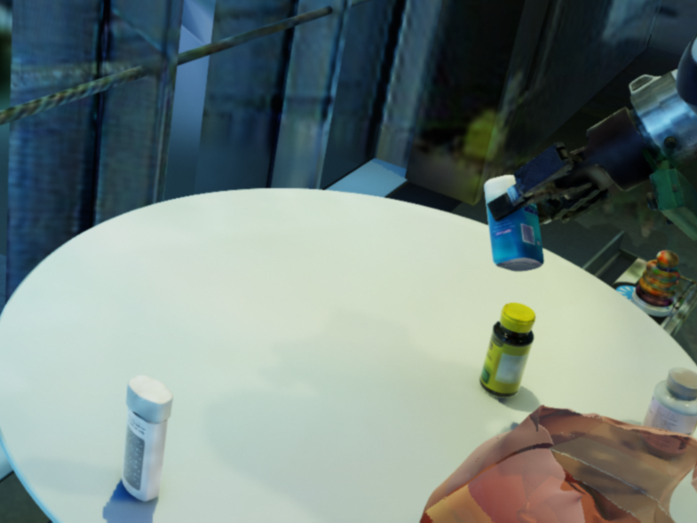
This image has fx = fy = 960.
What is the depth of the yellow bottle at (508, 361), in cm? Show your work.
Physical size ≈ 4.9 cm
Endpoints: (485, 355), (525, 366)
Size in pixels = √((525 − 485)² + (366 − 355)²) = 41 px
Distance from the camera = focal length × physical size ÷ size in pixels = 960 × 4.9 ÷ 41 = 114.7 cm
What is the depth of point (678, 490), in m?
1.06
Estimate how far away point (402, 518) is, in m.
0.96
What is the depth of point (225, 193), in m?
1.55
